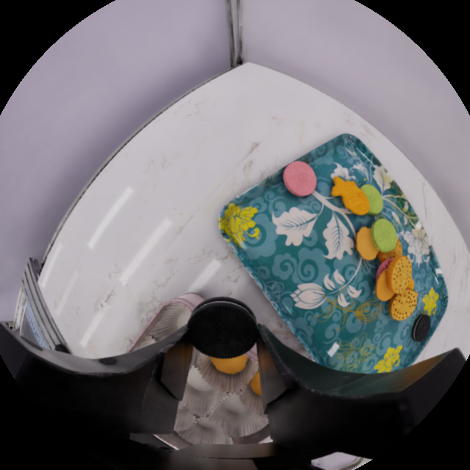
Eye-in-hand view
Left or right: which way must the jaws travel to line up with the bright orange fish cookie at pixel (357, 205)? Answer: right
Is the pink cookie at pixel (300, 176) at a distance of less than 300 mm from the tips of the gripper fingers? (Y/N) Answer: Y
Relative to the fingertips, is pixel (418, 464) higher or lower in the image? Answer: lower
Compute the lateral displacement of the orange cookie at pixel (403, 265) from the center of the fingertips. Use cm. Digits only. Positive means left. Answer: -21.4
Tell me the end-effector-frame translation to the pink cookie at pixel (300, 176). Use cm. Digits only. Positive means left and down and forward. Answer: -8.8, -6.6, 14.6
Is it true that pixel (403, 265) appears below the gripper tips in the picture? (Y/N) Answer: N
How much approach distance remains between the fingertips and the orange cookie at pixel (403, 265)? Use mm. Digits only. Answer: 46
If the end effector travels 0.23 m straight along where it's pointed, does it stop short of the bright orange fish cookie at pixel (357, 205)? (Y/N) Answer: N
